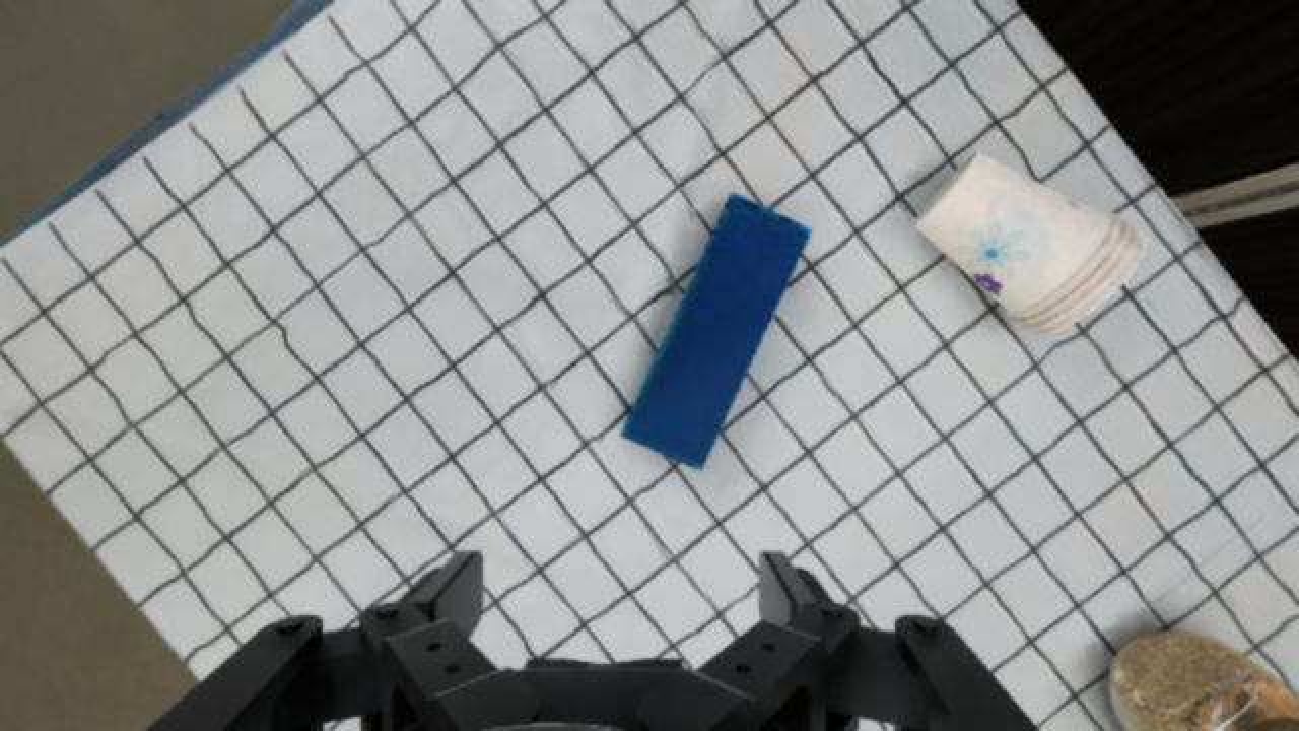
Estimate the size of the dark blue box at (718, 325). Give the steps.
Physical size ~ 15.6 cm
Opposite edges: (660, 452), (771, 211)
Apparent size = sqrt((771 - 660)**2 + (452 - 211)**2) = 265 px
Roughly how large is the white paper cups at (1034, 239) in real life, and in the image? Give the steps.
Physical size ~ 9.8 cm
Opposite edges: (960, 166), (1076, 280)
Apparent size = sqrt((1076 - 960)**2 + (280 - 166)**2) = 163 px
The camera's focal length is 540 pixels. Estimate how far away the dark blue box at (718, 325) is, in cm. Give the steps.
Distance from the camera = focal length * physical size / apparent size = 540 * 15.6 / 265 = 31.8 cm
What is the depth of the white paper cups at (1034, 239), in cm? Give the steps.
Distance from the camera = focal length * physical size / apparent size = 540 * 9.8 / 163 = 32.5 cm
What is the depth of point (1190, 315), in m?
0.353
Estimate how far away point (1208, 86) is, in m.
0.615
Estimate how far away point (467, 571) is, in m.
0.154
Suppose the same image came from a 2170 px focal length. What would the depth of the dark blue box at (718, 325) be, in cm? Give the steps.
Distance from the camera = focal length * physical size / apparent size = 2170 * 15.6 / 265 = 127.7 cm
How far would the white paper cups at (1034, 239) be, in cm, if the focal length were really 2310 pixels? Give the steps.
Distance from the camera = focal length * physical size / apparent size = 2310 * 9.8 / 163 = 138.9 cm
